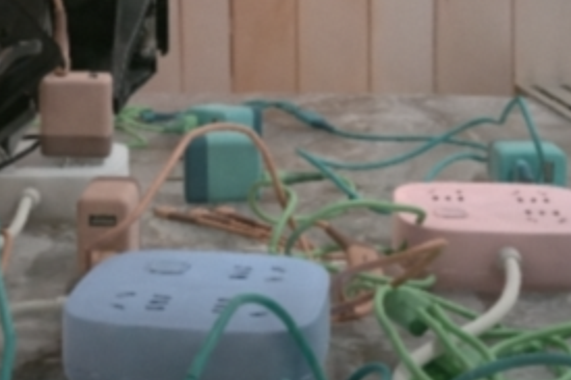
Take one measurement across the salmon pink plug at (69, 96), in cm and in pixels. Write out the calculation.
Real size ~ 4.1 cm
Edges: (39, 96), (111, 96)
Size in pixels = 111 - 39 = 72 px
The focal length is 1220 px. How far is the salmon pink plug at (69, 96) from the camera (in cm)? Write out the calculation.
Depth = focal length * real size / size in pixels = 1220 * 4.1 / 72 = 69.5 cm
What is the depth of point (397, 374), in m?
0.426
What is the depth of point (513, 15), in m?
1.208
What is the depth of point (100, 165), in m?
0.701
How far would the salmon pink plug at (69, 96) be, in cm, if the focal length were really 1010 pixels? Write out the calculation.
Depth = focal length * real size / size in pixels = 1010 * 4.1 / 72 = 57.5 cm
